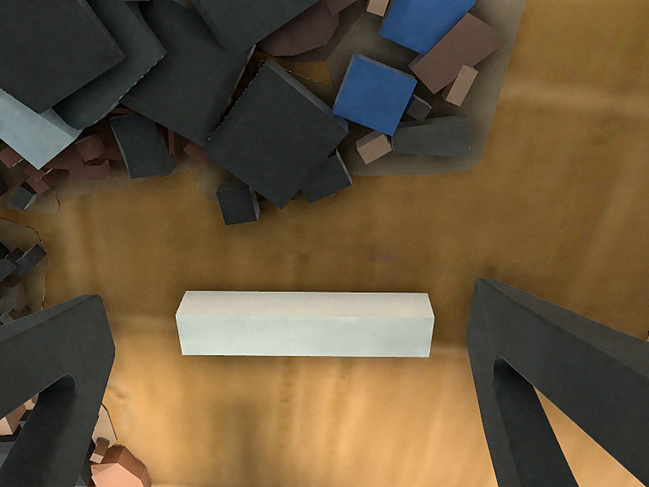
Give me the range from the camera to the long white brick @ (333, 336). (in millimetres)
Looks like 96mm.
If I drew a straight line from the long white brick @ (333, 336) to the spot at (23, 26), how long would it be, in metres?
They're about 0.069m apart.
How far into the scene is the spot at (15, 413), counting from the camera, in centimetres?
Maybe 11.3cm.
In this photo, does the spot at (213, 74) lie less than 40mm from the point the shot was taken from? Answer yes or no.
no
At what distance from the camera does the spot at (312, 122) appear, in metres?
Depth: 0.076m.
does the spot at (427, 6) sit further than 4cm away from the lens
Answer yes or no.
yes
